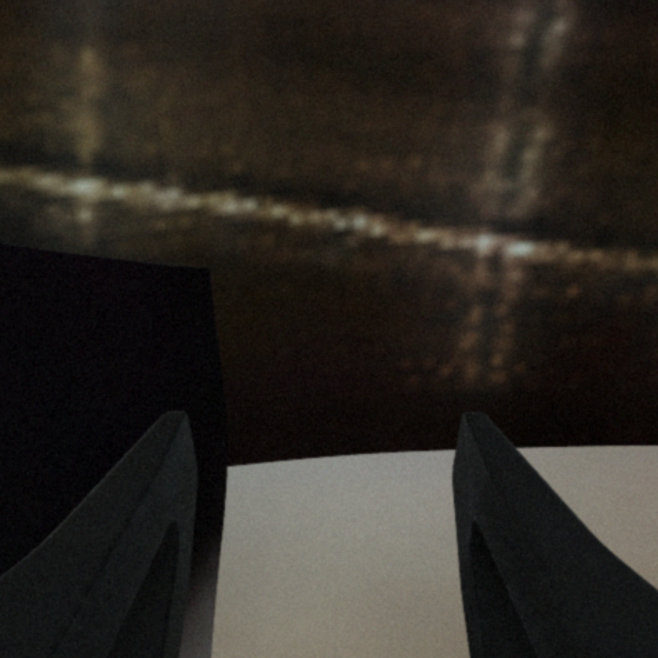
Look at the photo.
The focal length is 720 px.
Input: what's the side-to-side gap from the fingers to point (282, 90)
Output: My estimate is 7 mm left.
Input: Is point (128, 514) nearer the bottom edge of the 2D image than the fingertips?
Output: Yes.
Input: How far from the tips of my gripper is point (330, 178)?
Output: Estimated at 42 mm.
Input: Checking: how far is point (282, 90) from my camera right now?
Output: Somewhere near 112 mm.
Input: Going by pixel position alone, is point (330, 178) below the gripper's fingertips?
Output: No.
